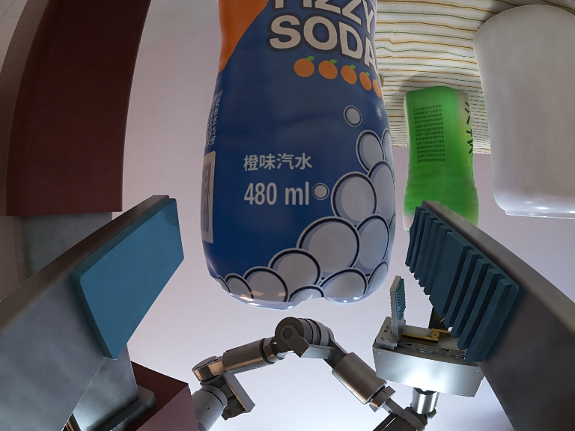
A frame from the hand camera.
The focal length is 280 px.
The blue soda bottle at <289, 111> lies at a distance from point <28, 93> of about 23.5 centimeters.
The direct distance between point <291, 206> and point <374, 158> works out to 2.7 centimeters.
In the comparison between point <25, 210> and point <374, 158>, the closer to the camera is point <374, 158>.
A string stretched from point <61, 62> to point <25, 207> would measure 13.0 centimeters.
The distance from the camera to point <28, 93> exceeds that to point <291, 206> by 7.3 centimeters.
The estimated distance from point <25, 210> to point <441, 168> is 32.4 centimeters.
